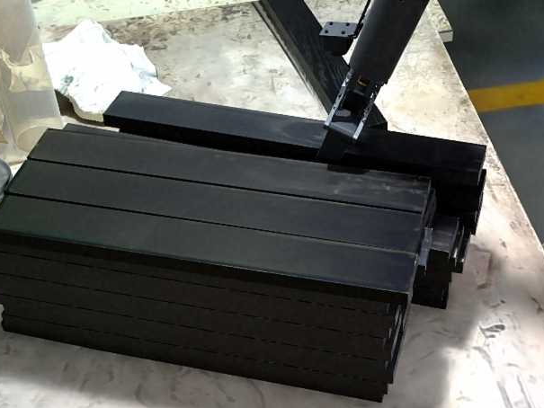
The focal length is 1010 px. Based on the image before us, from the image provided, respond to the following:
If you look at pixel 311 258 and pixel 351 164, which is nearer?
pixel 311 258

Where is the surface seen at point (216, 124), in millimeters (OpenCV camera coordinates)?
(-57, -81, 1033)

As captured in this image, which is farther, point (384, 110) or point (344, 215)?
point (384, 110)

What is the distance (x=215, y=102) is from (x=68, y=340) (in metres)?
0.421

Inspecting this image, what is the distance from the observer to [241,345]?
933 mm

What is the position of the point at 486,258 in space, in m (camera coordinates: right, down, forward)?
(0.226, 0.057, 1.063)

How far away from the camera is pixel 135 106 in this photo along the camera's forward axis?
3.493ft

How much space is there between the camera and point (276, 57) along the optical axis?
1.374 metres

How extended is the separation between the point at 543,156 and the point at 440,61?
4.001 feet

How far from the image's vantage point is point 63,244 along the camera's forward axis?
90.4cm

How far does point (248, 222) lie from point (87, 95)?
459mm

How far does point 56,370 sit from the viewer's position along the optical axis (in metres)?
0.987

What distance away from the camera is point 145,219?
0.915 metres

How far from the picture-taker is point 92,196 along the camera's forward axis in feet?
3.100

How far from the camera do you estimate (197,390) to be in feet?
3.149

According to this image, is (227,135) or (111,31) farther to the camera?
(111,31)

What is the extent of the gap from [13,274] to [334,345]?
12.28 inches
